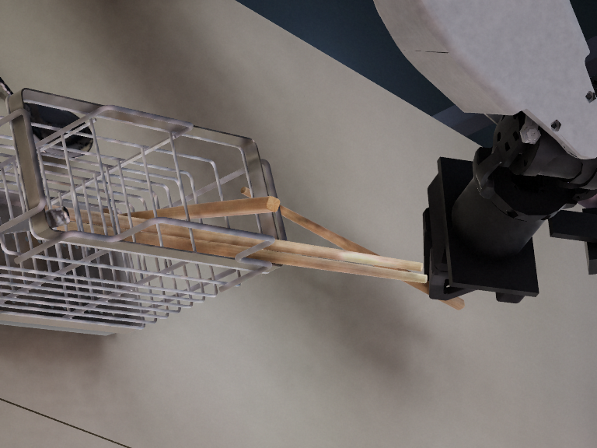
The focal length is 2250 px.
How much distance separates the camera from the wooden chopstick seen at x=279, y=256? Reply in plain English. The distance between the camera and the wooden chopstick seen at x=279, y=256 comes out to 1.31 m.
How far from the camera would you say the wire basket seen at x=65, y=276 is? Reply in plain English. From where the picture was taken, the wire basket seen at x=65, y=276 is about 1.25 m away.
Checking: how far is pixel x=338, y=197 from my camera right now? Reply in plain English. Looking through the camera, pixel x=338, y=197 is about 1.67 m away.
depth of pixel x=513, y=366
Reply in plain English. The depth at pixel x=513, y=366 is 1.78 m.
